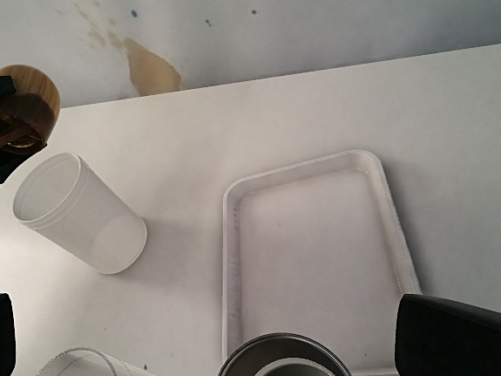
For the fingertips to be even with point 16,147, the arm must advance 13.2 inches.
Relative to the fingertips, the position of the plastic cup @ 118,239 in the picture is higher.
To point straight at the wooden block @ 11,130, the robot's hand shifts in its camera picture up.
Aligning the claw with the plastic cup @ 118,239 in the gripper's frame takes 4.0 inches to the left and 2.1 inches down.
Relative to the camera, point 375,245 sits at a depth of 14.5 inches.
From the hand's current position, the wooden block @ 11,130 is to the left.
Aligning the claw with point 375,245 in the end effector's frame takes 6.6 inches to the right and 1.6 inches down.
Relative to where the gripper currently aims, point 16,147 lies 8.2 inches to the left and 2.2 inches up.
